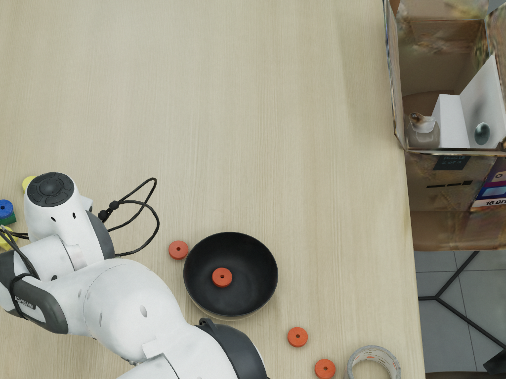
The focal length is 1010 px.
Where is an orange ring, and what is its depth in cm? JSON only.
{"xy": [320, 374], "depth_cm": 177.6}
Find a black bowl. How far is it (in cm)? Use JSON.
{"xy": [232, 247], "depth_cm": 187.7}
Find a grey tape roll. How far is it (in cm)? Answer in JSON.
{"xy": [366, 354], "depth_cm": 178.0}
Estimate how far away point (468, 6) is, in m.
2.220
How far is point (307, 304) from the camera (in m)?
1.856
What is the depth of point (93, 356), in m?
1.775
